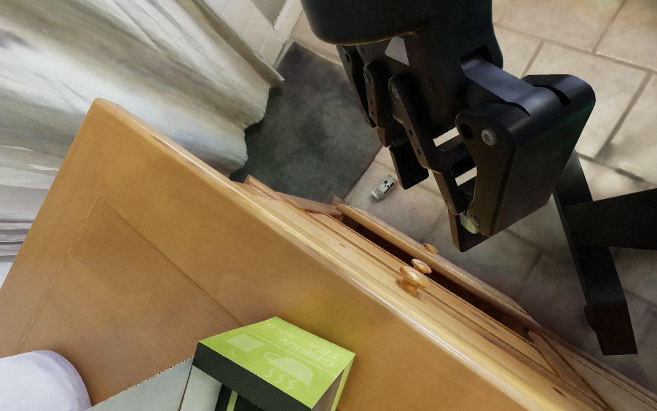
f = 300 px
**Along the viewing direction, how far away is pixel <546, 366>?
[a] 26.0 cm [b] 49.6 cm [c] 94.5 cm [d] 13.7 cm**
b

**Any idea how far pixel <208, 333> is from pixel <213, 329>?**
0.6 cm

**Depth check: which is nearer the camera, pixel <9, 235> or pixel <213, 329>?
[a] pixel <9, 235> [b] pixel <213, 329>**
b

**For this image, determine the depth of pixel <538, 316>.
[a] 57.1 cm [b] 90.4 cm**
b

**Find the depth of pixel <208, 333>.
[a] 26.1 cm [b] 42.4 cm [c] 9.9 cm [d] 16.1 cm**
a

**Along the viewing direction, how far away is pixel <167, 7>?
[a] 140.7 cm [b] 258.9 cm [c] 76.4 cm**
c

